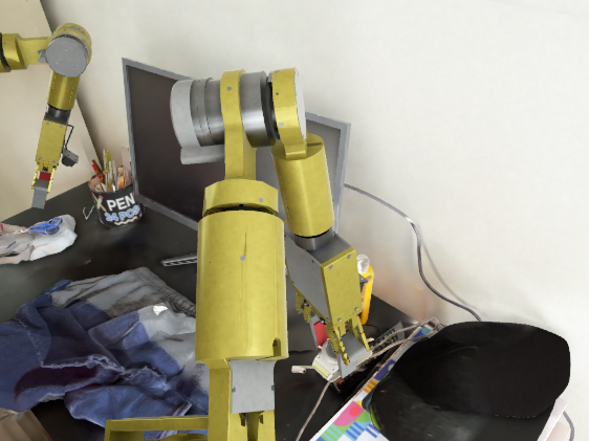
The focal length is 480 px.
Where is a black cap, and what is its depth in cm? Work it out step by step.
Pixel: (496, 365)
Endpoints: (399, 357), (570, 376)
Apparent span = sqrt((570 - 399)^2 + (376 - 357)^2) = 172 px
Actual span: about 22.3 cm
Depth = focal length * actual span / apparent span = 480 * 22.3 / 172 = 62.2 cm
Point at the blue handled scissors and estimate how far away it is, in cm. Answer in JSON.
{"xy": [47, 224], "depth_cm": 107.1}
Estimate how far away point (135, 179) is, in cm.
101.6
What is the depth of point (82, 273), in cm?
100.0
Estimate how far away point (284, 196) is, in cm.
45.2
